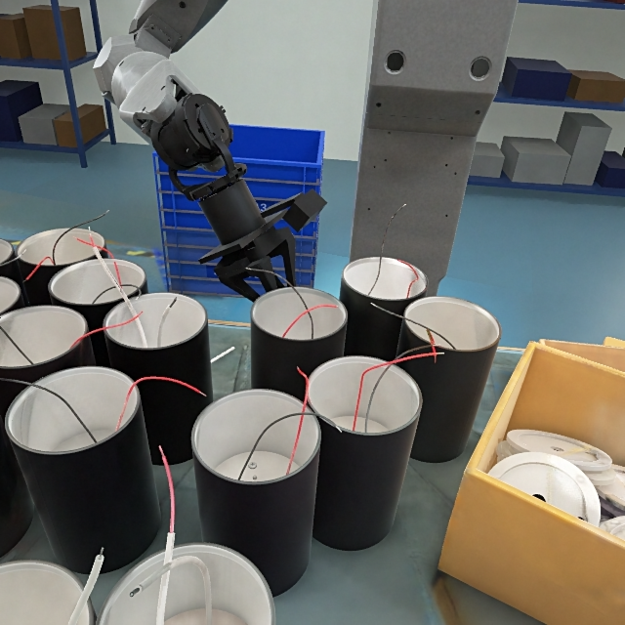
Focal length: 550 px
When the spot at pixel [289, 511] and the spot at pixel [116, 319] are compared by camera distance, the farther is the spot at pixel [116, 319].
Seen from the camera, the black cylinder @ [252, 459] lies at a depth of 47 cm.
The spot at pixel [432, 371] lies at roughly 52 cm from the camera.
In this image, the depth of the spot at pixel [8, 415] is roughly 40 cm.
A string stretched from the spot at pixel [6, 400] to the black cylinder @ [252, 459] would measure 22 cm.
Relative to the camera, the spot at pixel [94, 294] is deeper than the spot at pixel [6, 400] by 15 cm.
